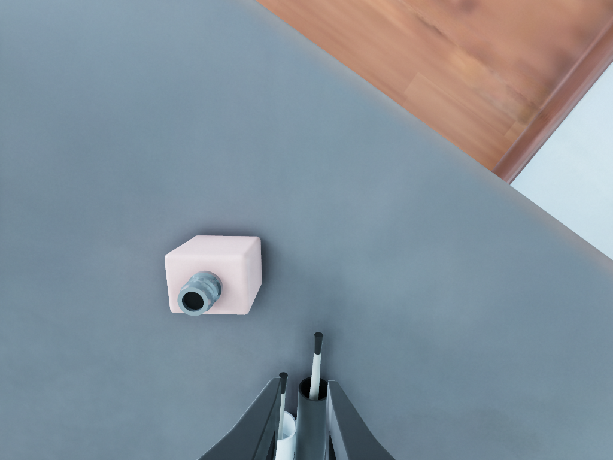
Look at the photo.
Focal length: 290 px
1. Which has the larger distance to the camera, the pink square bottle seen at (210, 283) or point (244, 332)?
point (244, 332)
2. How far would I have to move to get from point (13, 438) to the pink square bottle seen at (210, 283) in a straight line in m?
0.189 m
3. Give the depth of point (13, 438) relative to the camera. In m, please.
0.174 m
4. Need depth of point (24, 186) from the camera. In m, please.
0.137 m
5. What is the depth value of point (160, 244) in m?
0.142 m
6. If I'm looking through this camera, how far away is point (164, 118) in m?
0.128 m
